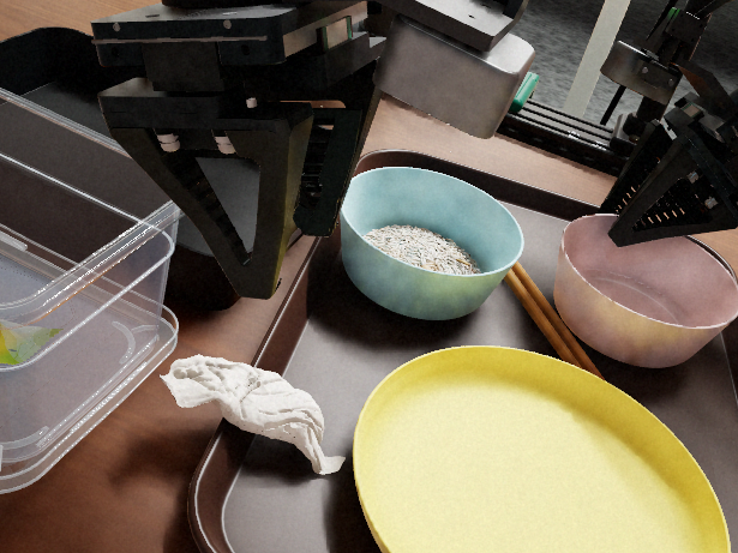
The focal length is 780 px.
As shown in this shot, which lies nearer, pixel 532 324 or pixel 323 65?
pixel 323 65

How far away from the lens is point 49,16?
28.83 inches

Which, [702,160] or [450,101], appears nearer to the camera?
[450,101]

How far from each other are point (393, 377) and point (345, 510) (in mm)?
77

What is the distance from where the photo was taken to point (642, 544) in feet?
1.237

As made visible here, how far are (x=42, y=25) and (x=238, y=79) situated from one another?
0.555m

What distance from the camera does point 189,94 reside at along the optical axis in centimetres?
24.5

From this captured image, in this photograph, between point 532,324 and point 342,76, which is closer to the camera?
point 342,76

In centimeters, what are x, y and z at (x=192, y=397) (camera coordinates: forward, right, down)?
(36.0, -8.1, 5.6)

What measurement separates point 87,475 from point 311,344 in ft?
0.470

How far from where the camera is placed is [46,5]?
29.52 inches

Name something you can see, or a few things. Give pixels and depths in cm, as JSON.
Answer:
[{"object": "crumpled white tissue", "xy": [227, 383], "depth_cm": 36.6}, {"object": "yellow plate", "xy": [449, 498], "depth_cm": 37.5}, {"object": "light blue bowl", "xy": [433, 196], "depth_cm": 54.5}]

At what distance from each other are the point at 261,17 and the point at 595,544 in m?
0.287

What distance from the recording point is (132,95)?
250 mm

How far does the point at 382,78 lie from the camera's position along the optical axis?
24.3cm

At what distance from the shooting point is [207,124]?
244 millimetres

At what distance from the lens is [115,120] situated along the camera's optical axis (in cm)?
25.5

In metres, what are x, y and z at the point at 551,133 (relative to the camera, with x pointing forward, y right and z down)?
(0.721, 0.168, -0.131)
